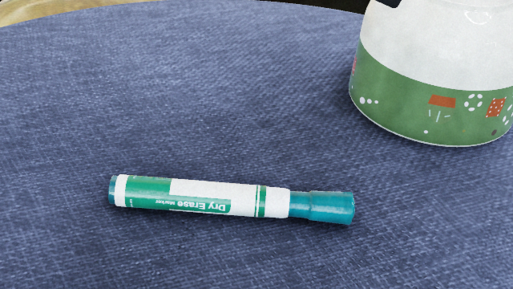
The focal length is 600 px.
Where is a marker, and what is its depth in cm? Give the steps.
Position in the image: (160, 199)
Opposite edges: (109, 189), (289, 203)
Span in the image = √((289 - 109)² + (203 - 189)²) = 181 px
Physical span ≈ 9.7 cm
Depth = focal length · physical span / span in the image = 600 · 9.7 / 181 = 32.2 cm
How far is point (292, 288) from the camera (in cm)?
29.1
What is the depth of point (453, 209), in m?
0.345
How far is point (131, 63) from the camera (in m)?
0.453
